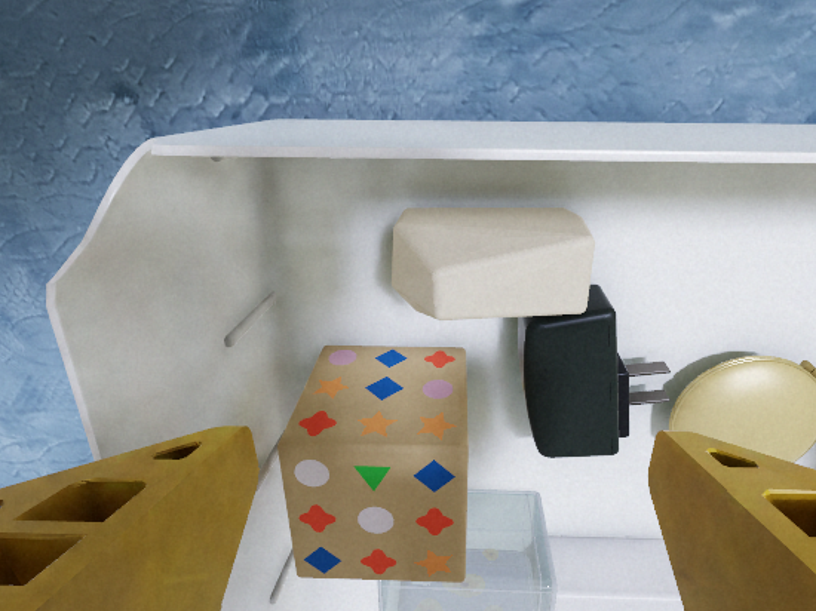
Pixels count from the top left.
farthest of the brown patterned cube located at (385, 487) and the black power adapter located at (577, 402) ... The black power adapter.
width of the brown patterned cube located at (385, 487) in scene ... 5.5 centimeters.
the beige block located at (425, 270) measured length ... 5.9 centimeters.
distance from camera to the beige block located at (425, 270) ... 14.0 centimeters.
